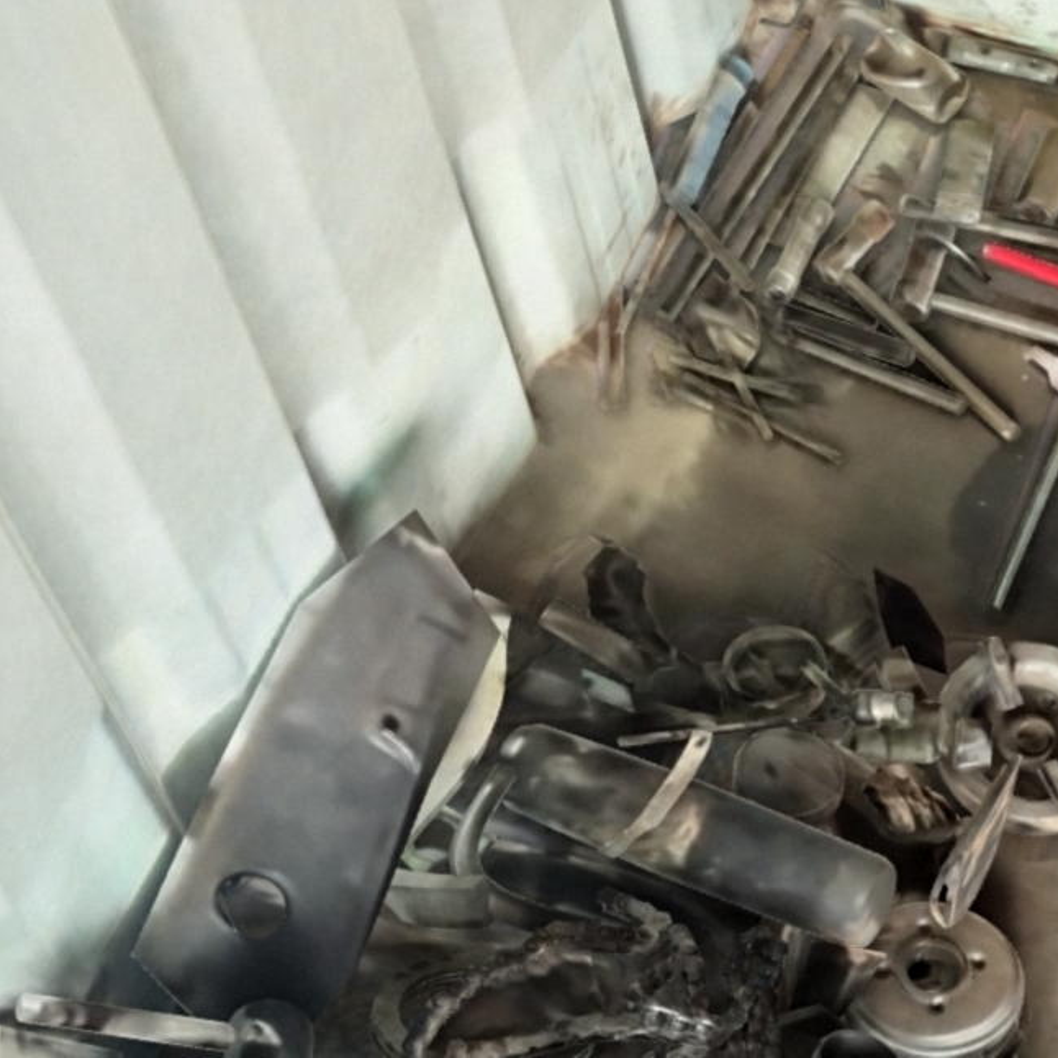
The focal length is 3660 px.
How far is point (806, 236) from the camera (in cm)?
236.4
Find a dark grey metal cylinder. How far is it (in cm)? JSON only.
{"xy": [857, 901], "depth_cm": 200.6}
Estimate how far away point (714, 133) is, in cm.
242.1
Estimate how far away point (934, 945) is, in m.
2.044
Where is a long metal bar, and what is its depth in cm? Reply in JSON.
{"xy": [741, 200], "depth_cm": 239.9}
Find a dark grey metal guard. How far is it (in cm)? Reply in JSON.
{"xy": [305, 759], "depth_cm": 201.3}
